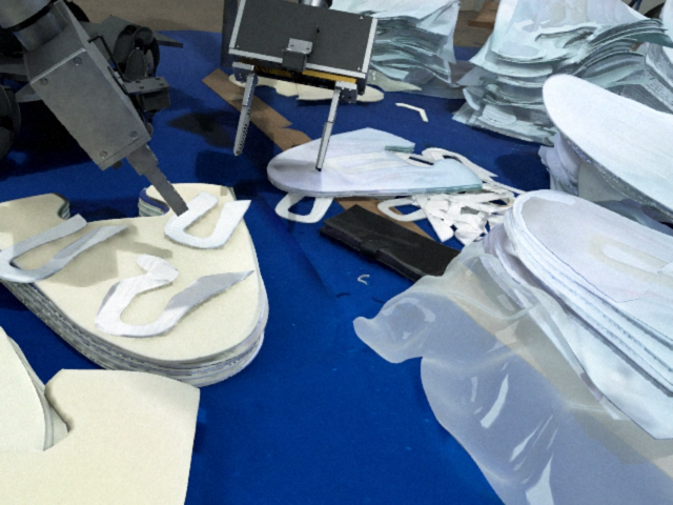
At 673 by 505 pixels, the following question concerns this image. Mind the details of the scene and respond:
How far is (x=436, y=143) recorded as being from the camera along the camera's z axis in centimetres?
123.3

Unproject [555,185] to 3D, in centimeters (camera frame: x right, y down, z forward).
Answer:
(36.3, -11.0, 107.7)

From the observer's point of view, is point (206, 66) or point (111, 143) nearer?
point (111, 143)

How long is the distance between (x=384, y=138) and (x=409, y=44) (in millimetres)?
396

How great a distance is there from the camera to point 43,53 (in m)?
0.457

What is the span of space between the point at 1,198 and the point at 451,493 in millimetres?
640

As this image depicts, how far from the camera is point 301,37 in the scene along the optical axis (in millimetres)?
744

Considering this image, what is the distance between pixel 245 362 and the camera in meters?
0.594

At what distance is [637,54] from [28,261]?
3.602 ft

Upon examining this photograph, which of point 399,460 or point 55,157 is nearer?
point 399,460

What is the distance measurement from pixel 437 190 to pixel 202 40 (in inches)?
37.81

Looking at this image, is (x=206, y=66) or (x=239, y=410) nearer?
(x=239, y=410)

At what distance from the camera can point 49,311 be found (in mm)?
592

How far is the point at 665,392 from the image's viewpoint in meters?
0.583

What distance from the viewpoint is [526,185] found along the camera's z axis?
1.110 meters

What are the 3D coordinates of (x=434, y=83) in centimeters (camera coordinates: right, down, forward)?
(24.3, -41.8, 161.0)

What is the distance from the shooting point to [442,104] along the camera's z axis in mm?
1474

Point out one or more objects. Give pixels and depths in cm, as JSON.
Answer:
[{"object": "black phone wallet", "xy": [372, 235], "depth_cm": 82.9}]
